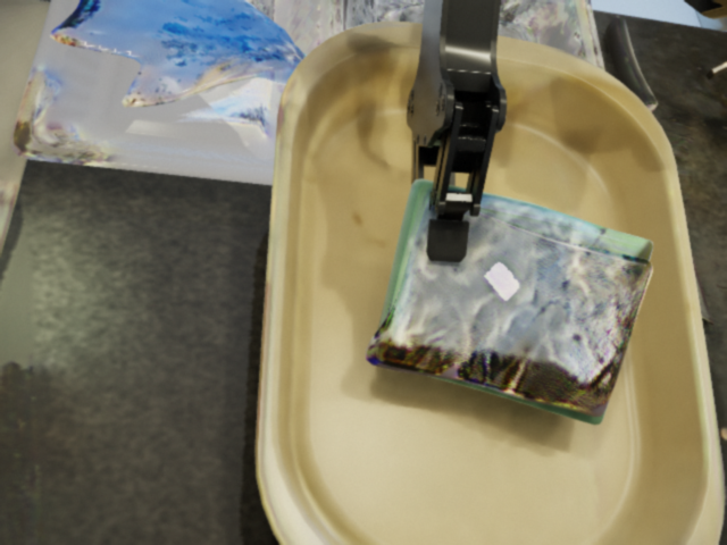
Which of the surface at (361,278) and the surface at (520,116) is at the front, depth-wise? -> surface at (361,278)
How far do you reckon the surface at (478,382) is from the surface at (520,116)? I need it in cm. Digits only. -> 19.0
Out of the surface at (543,491) and the surface at (578,80), which one is the farther away? -> surface at (578,80)
